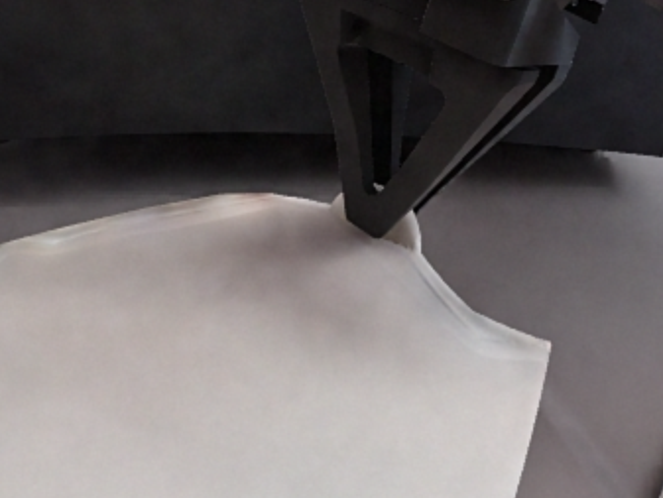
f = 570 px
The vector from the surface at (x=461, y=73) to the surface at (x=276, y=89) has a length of 15.0 centimetres.
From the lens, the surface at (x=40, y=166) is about 29.1 centimetres away.
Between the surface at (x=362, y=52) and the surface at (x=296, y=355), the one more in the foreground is the surface at (x=296, y=355).
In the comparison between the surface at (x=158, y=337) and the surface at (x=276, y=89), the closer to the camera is the surface at (x=158, y=337).
